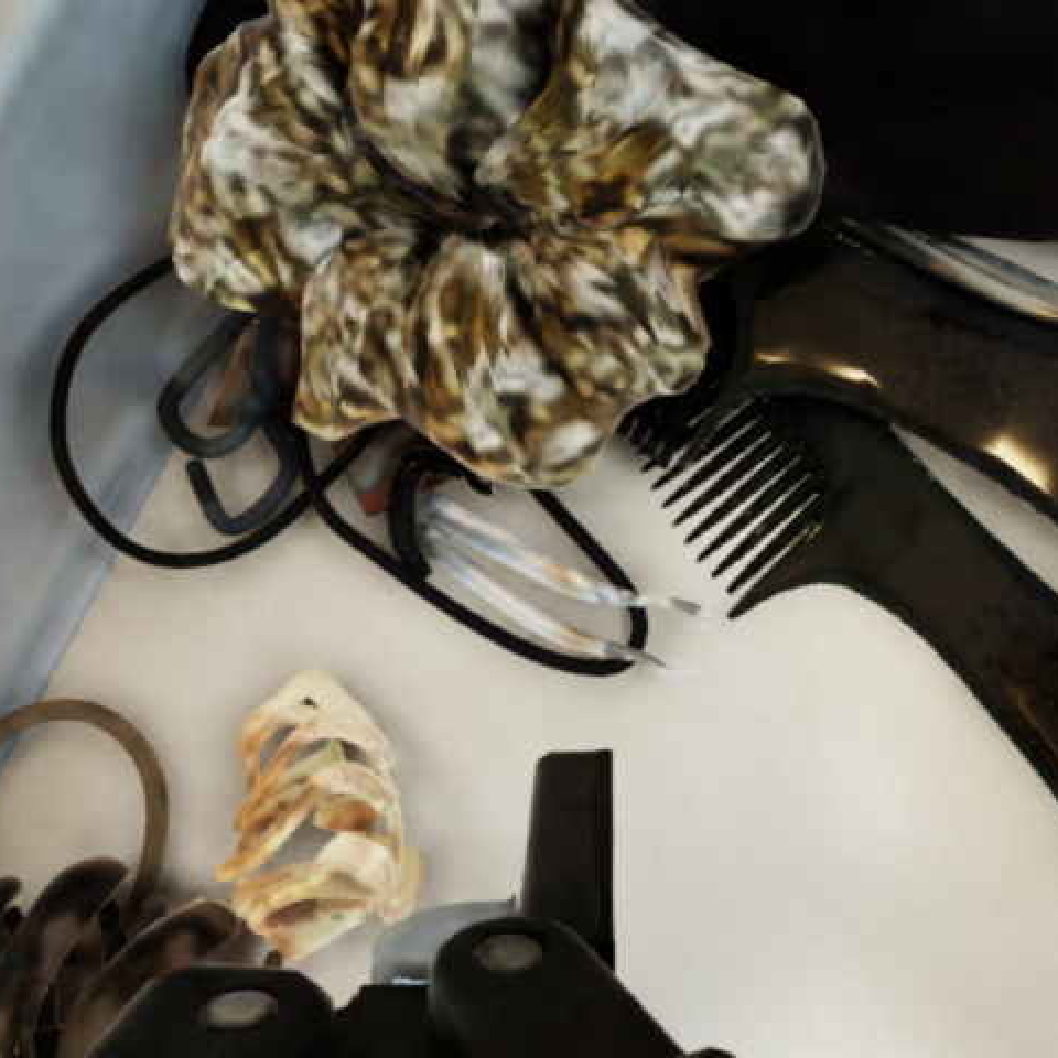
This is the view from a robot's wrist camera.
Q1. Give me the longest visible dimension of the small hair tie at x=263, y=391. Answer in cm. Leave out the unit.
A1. 4.3

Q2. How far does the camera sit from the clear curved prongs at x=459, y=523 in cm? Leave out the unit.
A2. 31.7

